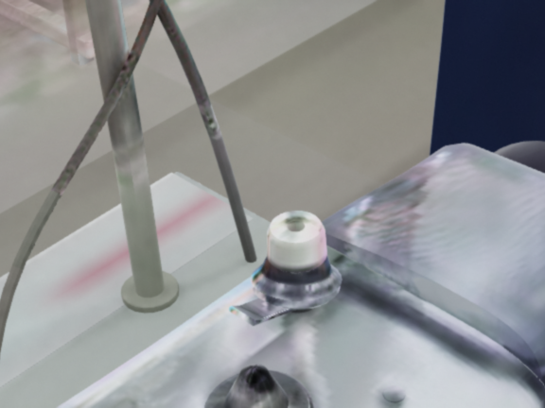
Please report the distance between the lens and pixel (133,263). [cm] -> 63.0 centimetres
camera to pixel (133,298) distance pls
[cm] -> 64.1 centimetres
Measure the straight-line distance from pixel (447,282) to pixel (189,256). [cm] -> 37.9 centimetres
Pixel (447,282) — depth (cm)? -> 30.7 centimetres
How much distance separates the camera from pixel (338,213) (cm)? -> 33.7 centimetres
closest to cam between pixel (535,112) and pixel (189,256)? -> pixel (189,256)
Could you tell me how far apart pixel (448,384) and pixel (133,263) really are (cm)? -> 36.1 centimetres
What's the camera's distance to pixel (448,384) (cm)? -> 28.8 centimetres
